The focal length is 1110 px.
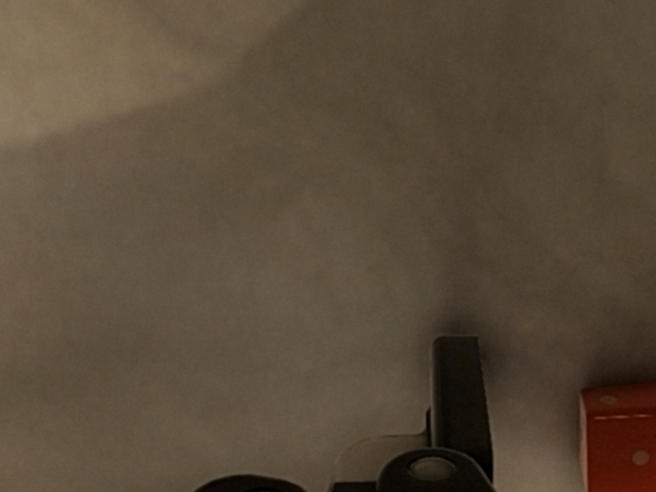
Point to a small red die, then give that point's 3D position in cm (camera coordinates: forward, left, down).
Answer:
(645, 456), at (16.3, -4.8, 3.2)

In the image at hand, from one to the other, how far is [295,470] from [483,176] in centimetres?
6.3

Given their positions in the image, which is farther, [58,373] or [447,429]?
[58,373]

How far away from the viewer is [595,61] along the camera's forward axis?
6.35 inches

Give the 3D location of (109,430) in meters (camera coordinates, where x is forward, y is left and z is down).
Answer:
(0.189, 0.036, 0.031)

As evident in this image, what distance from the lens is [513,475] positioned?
184 millimetres

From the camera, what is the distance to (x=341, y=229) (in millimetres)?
167

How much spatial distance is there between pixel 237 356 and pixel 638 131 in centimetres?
7.3

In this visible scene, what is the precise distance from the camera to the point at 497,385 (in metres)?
0.172

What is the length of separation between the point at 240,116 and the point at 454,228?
3.5cm

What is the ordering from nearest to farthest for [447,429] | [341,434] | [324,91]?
[447,429]
[324,91]
[341,434]

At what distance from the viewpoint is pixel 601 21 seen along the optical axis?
0.526ft

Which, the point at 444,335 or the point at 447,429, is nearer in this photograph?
the point at 447,429

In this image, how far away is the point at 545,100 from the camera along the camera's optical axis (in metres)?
0.161

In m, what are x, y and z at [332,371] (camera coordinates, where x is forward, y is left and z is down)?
(0.178, -0.001, 0.020)

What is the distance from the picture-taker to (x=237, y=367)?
0.182 m

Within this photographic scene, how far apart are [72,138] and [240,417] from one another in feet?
0.177

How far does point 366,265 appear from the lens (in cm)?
16.8
